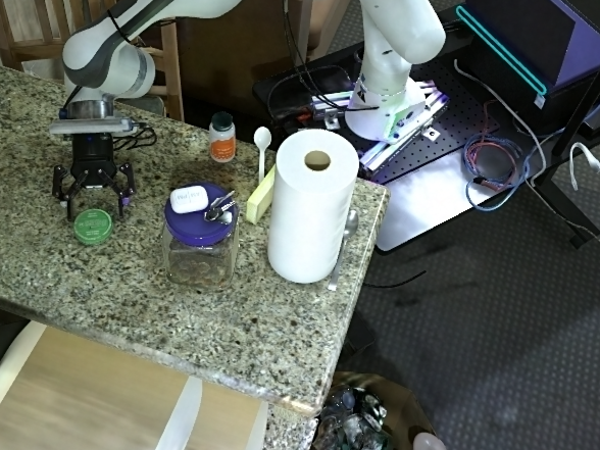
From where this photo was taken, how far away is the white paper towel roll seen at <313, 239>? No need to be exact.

1.2 meters or so.

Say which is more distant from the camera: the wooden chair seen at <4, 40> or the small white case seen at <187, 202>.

It would be the wooden chair.

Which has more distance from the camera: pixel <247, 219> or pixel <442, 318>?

It would be pixel <442, 318>.

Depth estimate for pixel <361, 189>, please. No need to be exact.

Estimated at 1.4 meters.

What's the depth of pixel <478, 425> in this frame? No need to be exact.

Close to 2.2 meters.

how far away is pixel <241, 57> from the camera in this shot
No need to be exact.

2.4 meters from the camera.

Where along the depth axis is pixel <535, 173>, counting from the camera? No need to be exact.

It's 1.8 meters away.

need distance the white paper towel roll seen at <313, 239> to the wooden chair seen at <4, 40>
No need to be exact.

1.2 meters or so.

